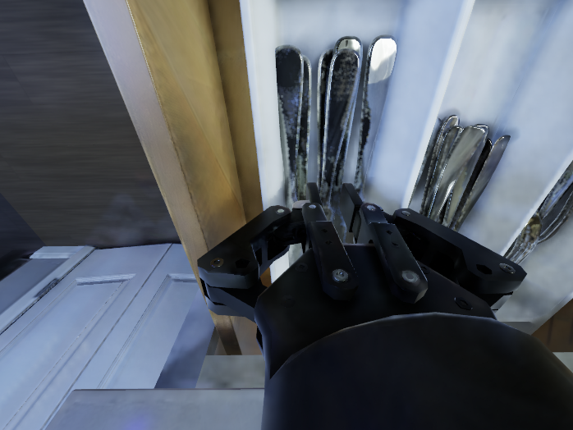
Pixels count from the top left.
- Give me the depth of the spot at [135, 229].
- That's 47.1 inches.
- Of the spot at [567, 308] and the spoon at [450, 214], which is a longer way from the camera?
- The spot at [567, 308] is further away.
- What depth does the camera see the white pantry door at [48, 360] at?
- 29.4 inches, roughly.
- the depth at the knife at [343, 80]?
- Approximately 5.4 inches.
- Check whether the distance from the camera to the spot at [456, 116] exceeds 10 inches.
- no
